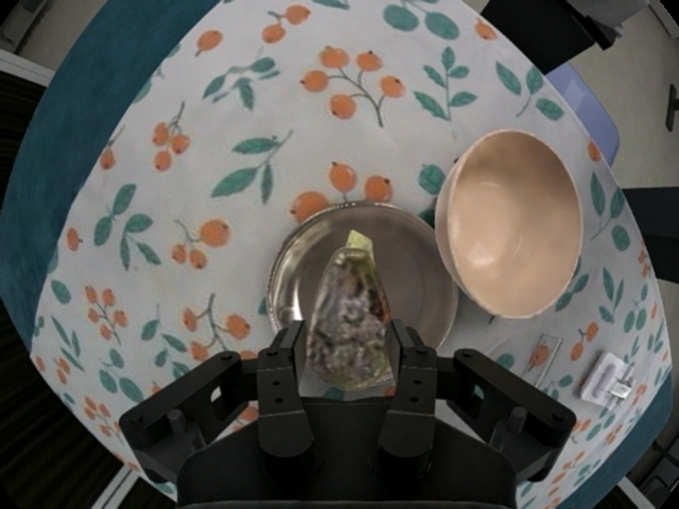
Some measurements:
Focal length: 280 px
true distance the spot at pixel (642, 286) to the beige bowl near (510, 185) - 28.3 cm
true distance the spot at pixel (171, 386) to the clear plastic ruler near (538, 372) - 30.9 cm
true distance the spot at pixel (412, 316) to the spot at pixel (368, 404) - 14.6 cm
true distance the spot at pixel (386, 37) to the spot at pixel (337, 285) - 20.6 cm
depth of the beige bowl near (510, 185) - 18.9 cm
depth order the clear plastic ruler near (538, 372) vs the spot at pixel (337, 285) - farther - the clear plastic ruler near (538, 372)
